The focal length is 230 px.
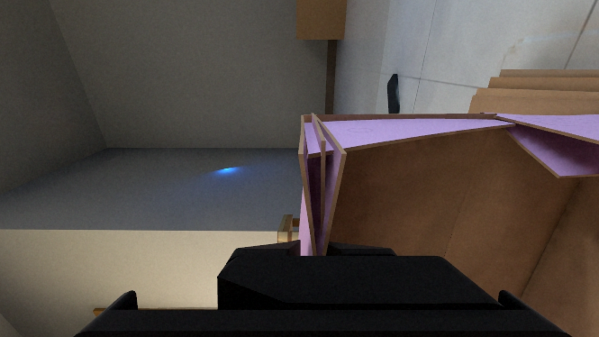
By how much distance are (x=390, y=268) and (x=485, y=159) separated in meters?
0.184

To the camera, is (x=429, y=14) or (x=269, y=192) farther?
(x=269, y=192)

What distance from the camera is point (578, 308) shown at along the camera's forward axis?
20.1 cm

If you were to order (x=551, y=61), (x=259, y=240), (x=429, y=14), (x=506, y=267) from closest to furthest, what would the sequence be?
1. (x=506, y=267)
2. (x=551, y=61)
3. (x=429, y=14)
4. (x=259, y=240)

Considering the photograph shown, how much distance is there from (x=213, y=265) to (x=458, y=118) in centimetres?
186.8

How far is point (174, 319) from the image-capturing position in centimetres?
4.7

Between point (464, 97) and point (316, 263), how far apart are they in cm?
56.7

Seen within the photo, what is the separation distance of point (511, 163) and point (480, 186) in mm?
29

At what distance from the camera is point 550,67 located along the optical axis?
1.027 ft

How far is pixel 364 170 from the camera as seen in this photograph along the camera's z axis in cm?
19.7

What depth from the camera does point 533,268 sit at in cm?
24.0

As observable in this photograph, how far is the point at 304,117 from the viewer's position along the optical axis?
175mm

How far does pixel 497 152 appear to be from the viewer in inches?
7.45

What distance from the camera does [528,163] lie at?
194 millimetres

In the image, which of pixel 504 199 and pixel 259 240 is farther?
pixel 259 240

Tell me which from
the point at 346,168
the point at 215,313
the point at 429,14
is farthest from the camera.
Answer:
the point at 429,14

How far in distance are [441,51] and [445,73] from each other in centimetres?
6.2

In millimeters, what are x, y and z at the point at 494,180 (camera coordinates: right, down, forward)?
(173, 11, 200)

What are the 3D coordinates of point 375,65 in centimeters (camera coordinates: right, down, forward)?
(36.8, -49.4, 112.6)

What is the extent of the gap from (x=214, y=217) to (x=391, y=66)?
147.4 centimetres

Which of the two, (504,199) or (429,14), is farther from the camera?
(429,14)

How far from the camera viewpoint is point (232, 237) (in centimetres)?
158.5

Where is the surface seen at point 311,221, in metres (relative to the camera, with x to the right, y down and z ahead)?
(0.005, 0.021, 0.091)
